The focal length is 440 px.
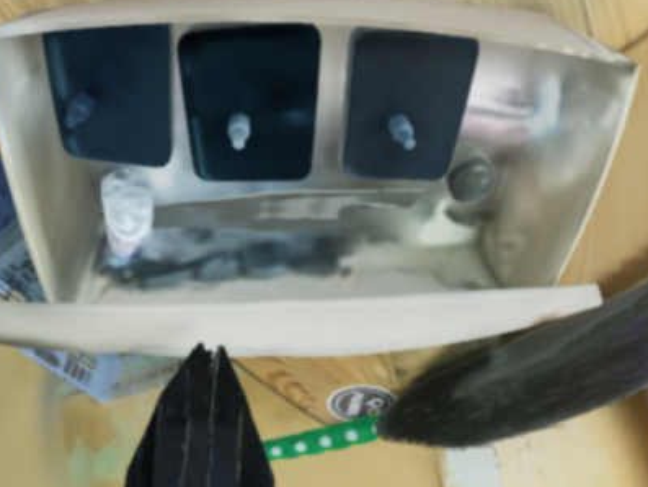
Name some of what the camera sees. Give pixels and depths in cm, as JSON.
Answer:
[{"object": "black rounded rectangular block", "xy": [242, 116], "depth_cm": 13.7}]

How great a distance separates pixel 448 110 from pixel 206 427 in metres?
0.133

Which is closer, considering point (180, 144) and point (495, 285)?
point (180, 144)

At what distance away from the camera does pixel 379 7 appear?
11.4 cm

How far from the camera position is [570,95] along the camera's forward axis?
146 mm

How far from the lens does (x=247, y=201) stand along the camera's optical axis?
16.9cm

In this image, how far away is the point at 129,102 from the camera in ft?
0.441

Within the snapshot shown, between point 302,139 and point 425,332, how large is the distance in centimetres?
8.4

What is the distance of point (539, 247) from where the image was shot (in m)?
0.176

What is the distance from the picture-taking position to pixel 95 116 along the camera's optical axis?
13.6 centimetres

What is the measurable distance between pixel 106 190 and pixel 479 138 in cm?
15.4

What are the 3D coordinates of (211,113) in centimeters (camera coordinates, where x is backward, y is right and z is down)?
(-14.3, -3.8, -4.5)

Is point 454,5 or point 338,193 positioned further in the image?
point 338,193

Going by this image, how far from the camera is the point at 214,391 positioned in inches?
3.98

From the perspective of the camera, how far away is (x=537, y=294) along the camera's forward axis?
15.4 centimetres

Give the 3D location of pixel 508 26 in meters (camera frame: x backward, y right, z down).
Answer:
(-0.122, 0.063, -0.067)

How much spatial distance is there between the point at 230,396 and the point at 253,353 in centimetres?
5.8
